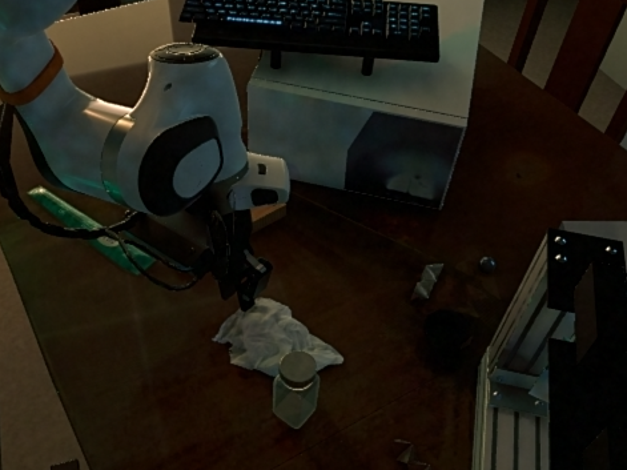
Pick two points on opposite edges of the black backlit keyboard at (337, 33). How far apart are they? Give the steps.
Physical size ≈ 39.0 cm
Endpoints: (178, 21), (439, 42)
Apparent size = sqrt((439 - 178)^2 + (42 - 21)^2) = 262 px
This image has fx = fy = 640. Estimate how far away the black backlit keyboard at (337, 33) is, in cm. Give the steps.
Distance from the camera = focal length * physical size / apparent size = 640 * 39.0 / 262 = 95.3 cm
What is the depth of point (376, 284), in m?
0.957
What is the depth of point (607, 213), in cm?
108.0
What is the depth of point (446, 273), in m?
0.977
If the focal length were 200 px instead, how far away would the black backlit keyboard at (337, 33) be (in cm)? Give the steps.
Distance from the camera = focal length * physical size / apparent size = 200 * 39.0 / 262 = 29.8 cm
